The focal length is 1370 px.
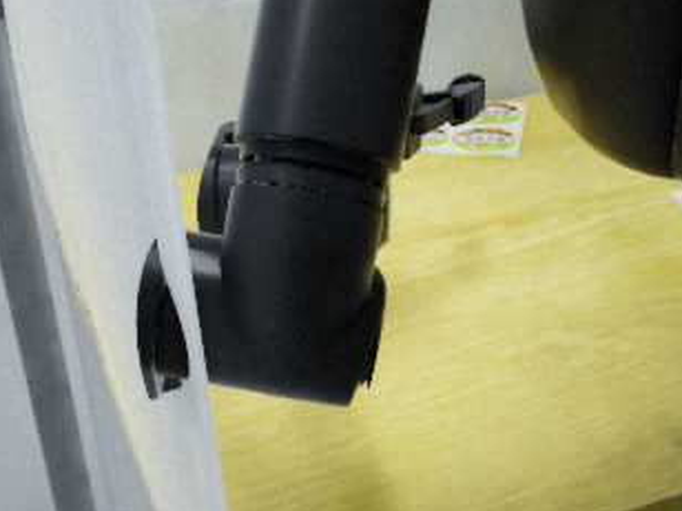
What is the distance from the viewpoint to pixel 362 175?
0.664m

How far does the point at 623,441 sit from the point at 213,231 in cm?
37.7

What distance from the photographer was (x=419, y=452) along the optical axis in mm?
1078

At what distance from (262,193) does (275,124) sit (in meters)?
0.033

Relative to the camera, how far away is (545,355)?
1.168m

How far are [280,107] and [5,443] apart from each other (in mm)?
1674

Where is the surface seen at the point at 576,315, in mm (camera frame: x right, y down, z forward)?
(208, 53, 1211)

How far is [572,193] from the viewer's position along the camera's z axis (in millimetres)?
1371

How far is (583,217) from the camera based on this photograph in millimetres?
1335

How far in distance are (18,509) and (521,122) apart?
1.046 metres

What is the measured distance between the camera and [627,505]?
1022 millimetres

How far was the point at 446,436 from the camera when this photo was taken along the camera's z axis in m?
1.091

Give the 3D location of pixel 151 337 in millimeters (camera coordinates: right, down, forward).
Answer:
(-93, 40, 679)

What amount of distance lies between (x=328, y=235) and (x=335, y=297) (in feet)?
0.109

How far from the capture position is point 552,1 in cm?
79.8

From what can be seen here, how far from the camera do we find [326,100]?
25.29 inches

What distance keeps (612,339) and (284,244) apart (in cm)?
60.1

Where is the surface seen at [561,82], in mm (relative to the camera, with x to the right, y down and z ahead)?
(135, -106, 841)
